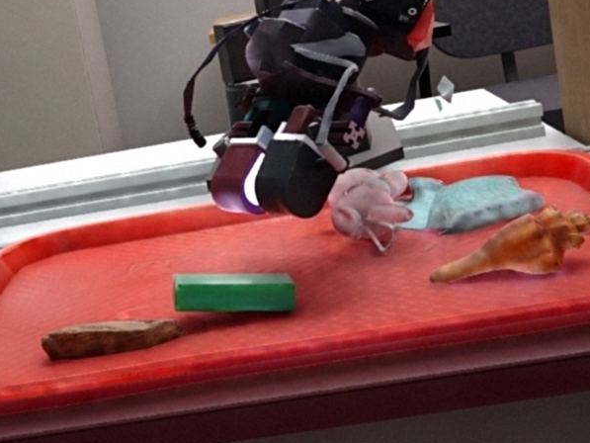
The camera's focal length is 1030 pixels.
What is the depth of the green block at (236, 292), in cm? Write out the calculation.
Physical size ≈ 6.2 cm
Edge pixels: (173, 292), (295, 292)
Size in pixels = 295 - 173 = 122 px
Distance = focal length * physical size / size in pixels = 1030 * 6.2 / 122 = 52.3 cm
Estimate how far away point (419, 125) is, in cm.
94.0
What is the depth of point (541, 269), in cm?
51.6
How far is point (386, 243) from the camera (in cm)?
61.9
